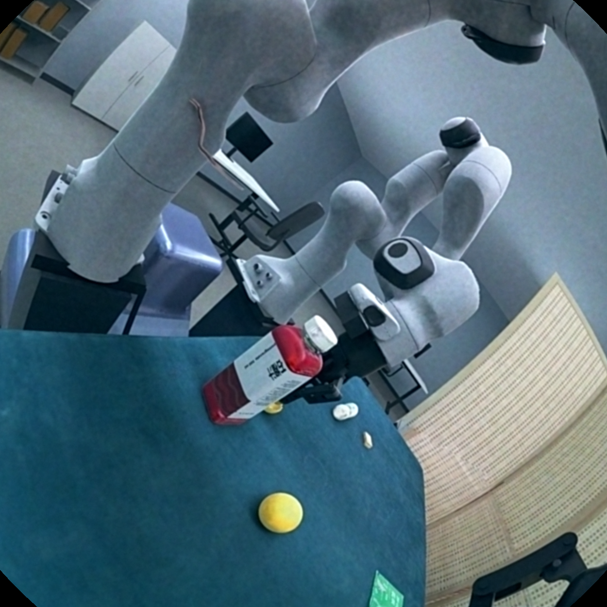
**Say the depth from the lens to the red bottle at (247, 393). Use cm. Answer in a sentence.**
It's 30.3 cm away.

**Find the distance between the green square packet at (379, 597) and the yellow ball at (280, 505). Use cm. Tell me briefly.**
28.1 cm

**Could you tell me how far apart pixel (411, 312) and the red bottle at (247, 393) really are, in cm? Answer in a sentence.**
My estimate is 23.4 cm.

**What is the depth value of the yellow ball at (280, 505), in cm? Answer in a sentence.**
It's roughly 25.0 cm from the lens.

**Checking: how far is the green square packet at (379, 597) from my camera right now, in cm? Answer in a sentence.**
It's 25.2 cm away.

